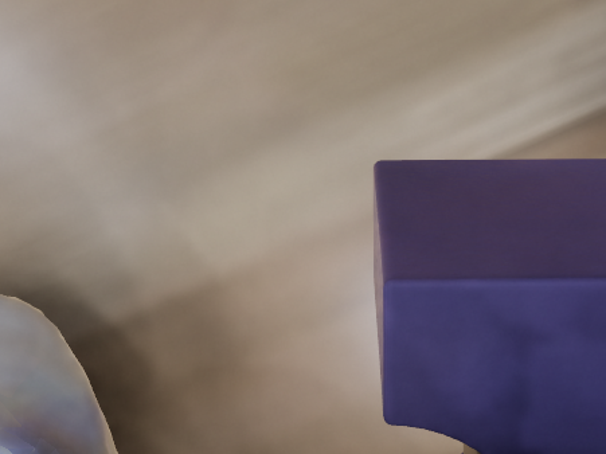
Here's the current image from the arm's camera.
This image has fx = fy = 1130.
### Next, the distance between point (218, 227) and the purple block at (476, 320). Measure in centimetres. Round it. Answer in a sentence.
Taking depth into account, point (218, 227) and the purple block at (476, 320) are 17 centimetres apart.

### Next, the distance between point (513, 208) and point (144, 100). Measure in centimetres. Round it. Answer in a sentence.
Taking depth into account, point (513, 208) and point (144, 100) are 15 centimetres apart.

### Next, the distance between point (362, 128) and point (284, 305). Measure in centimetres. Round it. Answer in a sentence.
Taking depth into account, point (362, 128) and point (284, 305) are 5 centimetres apart.

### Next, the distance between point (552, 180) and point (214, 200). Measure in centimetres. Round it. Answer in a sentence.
Taking depth into account, point (552, 180) and point (214, 200) are 15 centimetres apart.

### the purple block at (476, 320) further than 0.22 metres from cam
No.

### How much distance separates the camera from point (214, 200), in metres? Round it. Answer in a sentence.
The camera sees point (214, 200) at a depth of 0.29 metres.

